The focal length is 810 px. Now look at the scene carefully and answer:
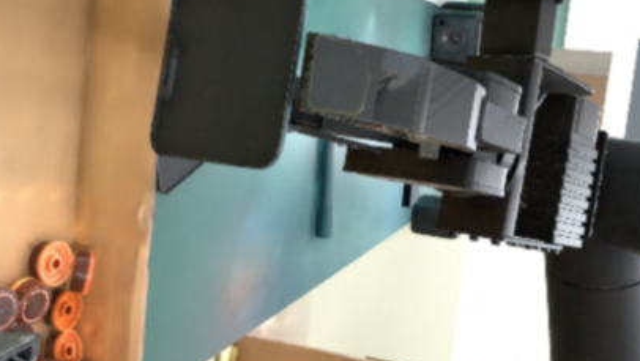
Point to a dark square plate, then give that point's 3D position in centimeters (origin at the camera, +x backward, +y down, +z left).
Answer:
(243, 52), at (-29.7, -4.7, 2.8)

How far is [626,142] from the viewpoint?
52.2 cm

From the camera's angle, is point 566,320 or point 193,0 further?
point 566,320

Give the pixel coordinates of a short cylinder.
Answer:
(46, 257)

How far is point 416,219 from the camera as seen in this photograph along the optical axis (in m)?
1.46

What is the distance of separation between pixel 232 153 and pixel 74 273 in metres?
0.23

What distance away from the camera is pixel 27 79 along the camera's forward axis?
452 millimetres

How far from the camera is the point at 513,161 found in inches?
15.77

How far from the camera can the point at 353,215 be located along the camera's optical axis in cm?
112.3

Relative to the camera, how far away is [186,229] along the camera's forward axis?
2.180 ft

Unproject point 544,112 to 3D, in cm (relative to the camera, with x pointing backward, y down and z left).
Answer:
(-46.1, -3.8, -12.7)

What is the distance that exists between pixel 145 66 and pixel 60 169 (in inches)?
3.19

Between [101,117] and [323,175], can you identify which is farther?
[323,175]

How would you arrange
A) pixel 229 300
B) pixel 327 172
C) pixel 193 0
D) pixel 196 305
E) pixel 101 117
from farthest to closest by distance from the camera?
pixel 327 172 → pixel 229 300 → pixel 196 305 → pixel 101 117 → pixel 193 0

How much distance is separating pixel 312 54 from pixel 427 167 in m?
0.12

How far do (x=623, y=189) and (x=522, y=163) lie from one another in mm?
128

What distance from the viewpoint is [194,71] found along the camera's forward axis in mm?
314

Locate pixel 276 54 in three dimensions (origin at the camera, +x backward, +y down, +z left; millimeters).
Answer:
(-285, -44, 15)

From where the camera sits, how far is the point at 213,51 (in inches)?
12.13
